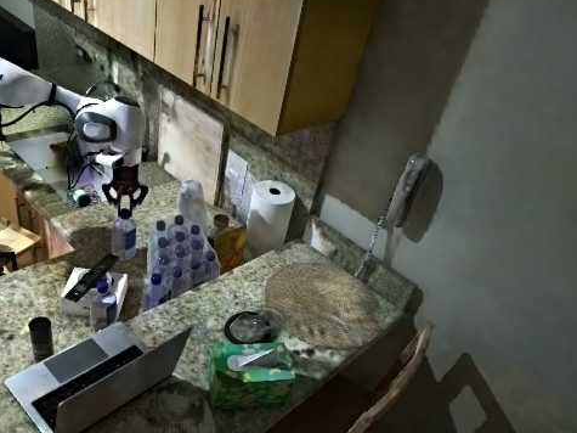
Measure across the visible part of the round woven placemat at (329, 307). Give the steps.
True size ≈ 37.7 cm
Opposite edges: (266, 287), (382, 325)
Size in pixels = √((382 − 266)² + (325 − 287)²) = 122 px
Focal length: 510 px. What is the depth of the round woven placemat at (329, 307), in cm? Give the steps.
Depth = focal length × true size ÷ size in pixels = 510 × 37.7 ÷ 122 = 157.6 cm
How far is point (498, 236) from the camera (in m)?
1.35
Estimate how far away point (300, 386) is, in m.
1.32
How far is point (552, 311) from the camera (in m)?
1.32
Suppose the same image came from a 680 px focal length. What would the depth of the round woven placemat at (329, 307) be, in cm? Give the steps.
Depth = focal length × true size ÷ size in pixels = 680 × 37.7 ÷ 122 = 210.1 cm
